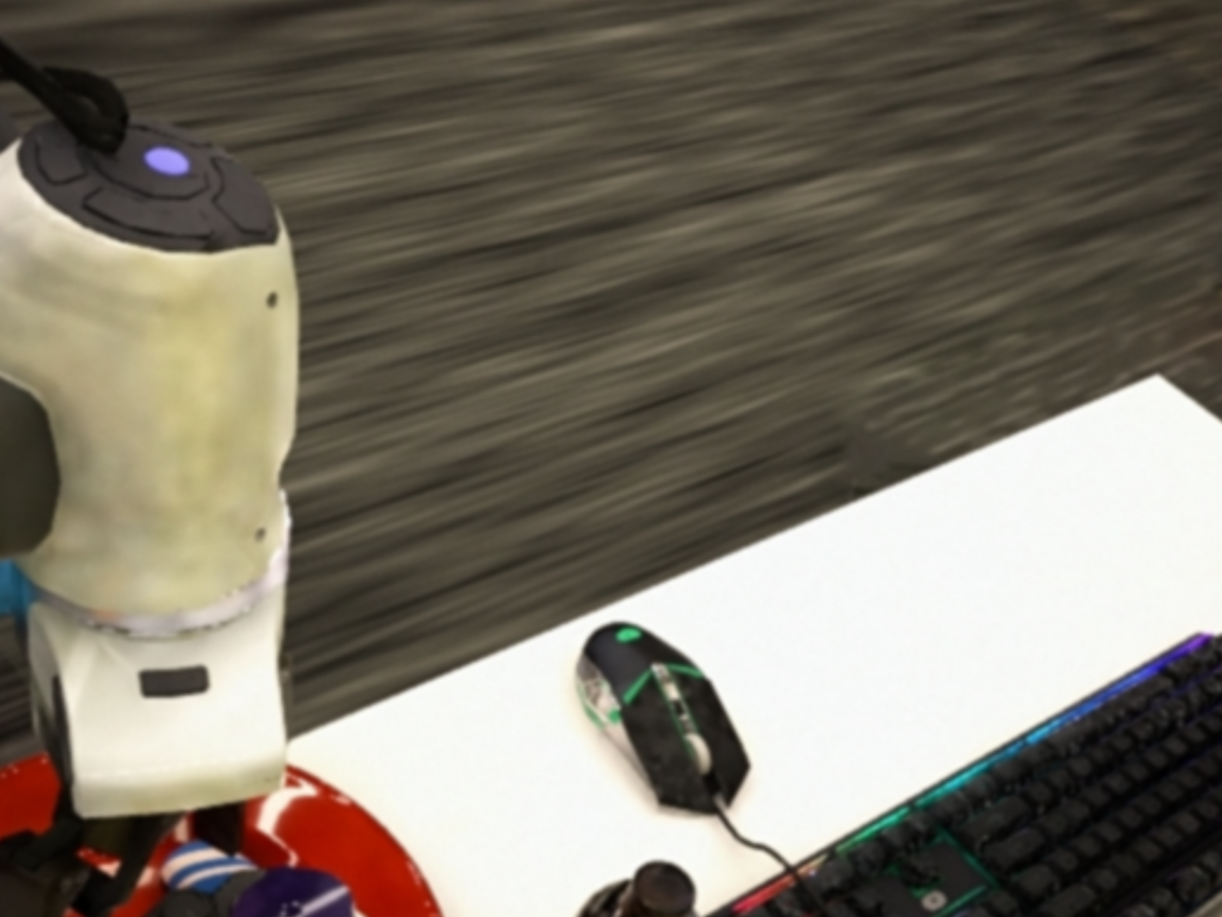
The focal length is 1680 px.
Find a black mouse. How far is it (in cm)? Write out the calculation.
Location: (649, 708)
Edge pixels: (595, 631), (732, 802)
Size in the image = sqrt((732 - 595)^2 + (802 - 631)^2) = 219 px
Real size ≈ 11.8 cm
Depth = focal length * real size / size in the image = 1680 * 11.8 / 219 = 90.5 cm
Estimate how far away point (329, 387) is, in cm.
222.6
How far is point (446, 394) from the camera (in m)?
2.274
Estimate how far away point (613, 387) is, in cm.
237.8
